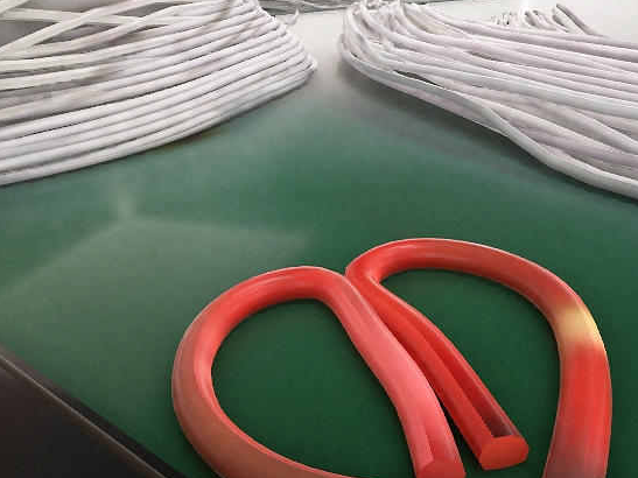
> Pixel (1, 281) nearer to the lens than pixel (320, 173)? Write 1 for yes and 0 for no.
1
> What's the depth to pixel (259, 352)? Measure in mm.
About 133 mm.
> Let me check the distance from pixel (5, 441) to pixel (259, 352). Measure in mm.
I'd say 47 mm.
> Which is nearer to us in this shot, pixel (5, 441) or pixel (154, 350)?
Pixel (5, 441).
> How far away does pixel (302, 189) sit from the point where this was shot? Measure in mm.
210 mm or so.
> Find the depth of pixel (209, 79). Measure in mm.
The camera is 285 mm from pixel (209, 79).
> Report the point-to-point distance between pixel (1, 281) and pixel (154, 350). Measure in mm.
Looks like 61 mm.
